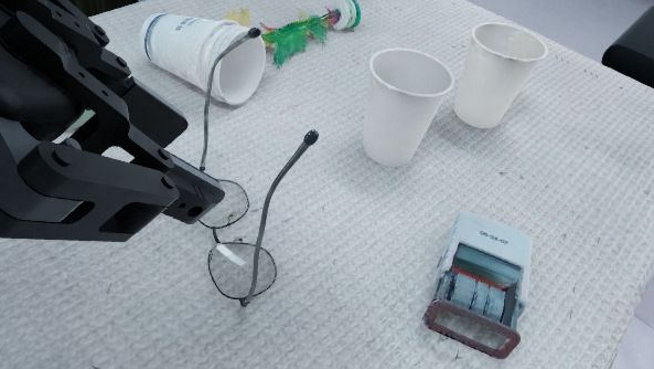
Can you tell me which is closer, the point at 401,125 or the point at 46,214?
the point at 46,214

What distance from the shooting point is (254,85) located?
0.53 meters

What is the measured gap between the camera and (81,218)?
0.14 meters

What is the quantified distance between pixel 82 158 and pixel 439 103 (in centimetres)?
35.3

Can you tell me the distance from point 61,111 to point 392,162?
362mm

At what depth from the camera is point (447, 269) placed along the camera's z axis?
0.38m

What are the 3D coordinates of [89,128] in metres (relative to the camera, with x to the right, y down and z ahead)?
(-0.079, -0.019, 0.171)

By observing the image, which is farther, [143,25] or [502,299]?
[143,25]

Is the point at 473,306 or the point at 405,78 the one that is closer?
the point at 473,306

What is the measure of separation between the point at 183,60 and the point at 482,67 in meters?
0.29

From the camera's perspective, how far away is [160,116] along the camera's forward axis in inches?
9.41

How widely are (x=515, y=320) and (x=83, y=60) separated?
12.04 inches

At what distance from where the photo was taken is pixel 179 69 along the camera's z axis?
1.641 feet

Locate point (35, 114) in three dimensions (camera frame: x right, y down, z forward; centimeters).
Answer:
(-8.1, -1.9, 14.3)

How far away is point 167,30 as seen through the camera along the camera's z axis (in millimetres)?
499

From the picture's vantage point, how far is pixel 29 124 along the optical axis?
152 mm

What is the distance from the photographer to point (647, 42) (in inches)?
51.97

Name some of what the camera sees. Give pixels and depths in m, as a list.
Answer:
- eyeglasses (237, 273): 0.377 m
- date stamp (479, 252): 0.398 m
